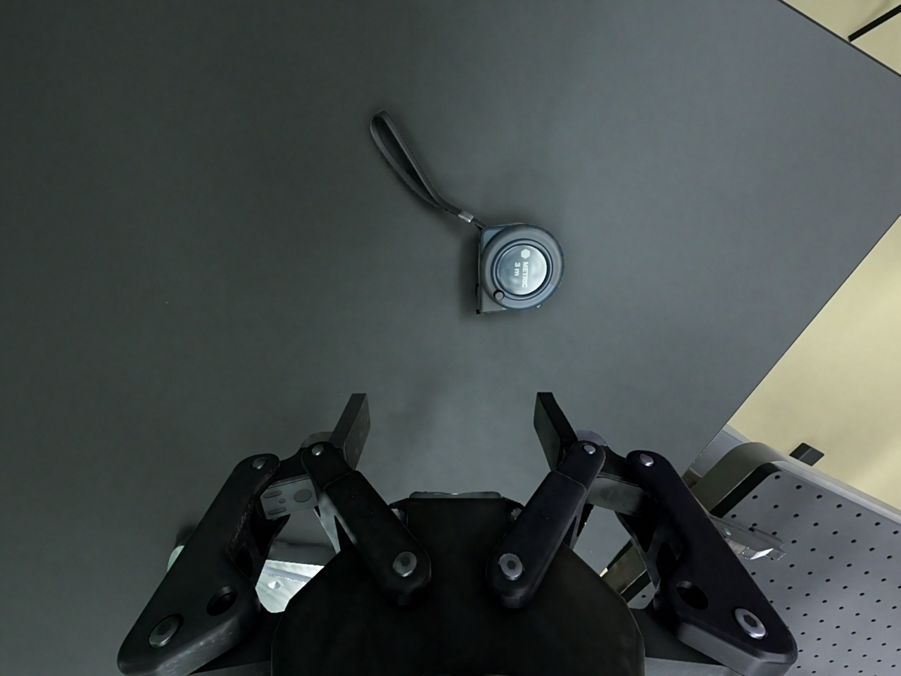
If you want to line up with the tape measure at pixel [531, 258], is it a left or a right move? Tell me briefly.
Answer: Right, judging by the image.
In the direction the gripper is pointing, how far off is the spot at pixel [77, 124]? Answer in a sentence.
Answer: I'd say 4 inches.
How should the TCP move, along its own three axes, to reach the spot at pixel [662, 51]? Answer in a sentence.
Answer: It's 5 inches right, 7 inches up and 4 inches forward in the gripper's frame.
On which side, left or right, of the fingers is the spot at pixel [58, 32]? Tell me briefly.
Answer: Should be left.
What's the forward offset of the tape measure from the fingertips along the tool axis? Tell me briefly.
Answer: 3 inches forward.
